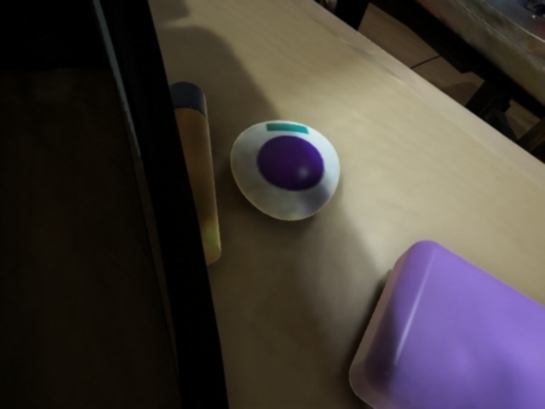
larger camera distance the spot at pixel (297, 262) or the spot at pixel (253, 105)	the spot at pixel (253, 105)
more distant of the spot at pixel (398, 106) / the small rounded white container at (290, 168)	the spot at pixel (398, 106)
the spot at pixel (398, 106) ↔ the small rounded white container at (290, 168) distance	10 centimeters
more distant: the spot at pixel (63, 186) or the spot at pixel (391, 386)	the spot at pixel (63, 186)
